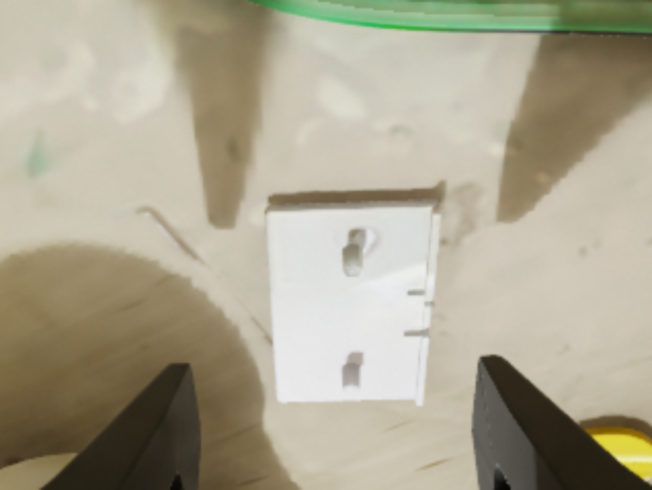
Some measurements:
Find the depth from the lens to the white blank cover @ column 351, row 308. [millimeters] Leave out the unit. 129
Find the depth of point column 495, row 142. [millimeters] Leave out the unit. 114
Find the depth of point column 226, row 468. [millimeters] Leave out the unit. 157
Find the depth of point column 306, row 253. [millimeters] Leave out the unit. 122
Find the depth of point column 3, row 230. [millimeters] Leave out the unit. 122
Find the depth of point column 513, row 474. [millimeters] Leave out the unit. 90
